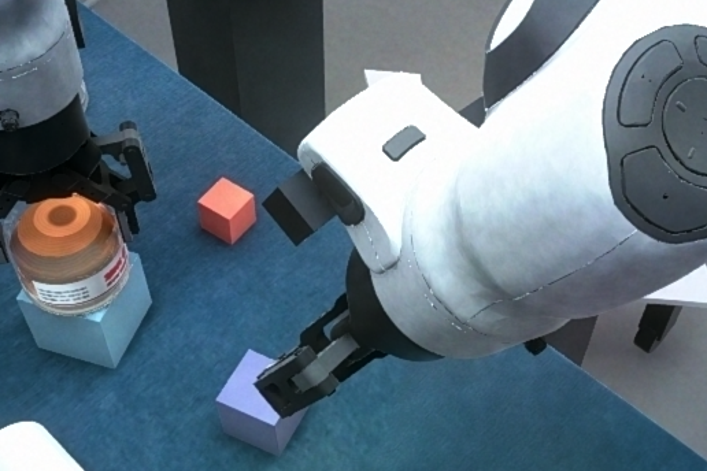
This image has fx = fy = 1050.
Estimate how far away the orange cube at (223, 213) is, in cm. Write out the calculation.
Real size ≈ 5.0 cm
Edges: (207, 229), (246, 191)
Apparent size = √((246 − 207)² + (229 − 191)²) = 54 px
Depth = focal length × real size ÷ apparent size = 1050 × 5.0 ÷ 54 = 97.2 cm
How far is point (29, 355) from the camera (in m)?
0.850
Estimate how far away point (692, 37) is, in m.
0.334
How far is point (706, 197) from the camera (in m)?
0.327
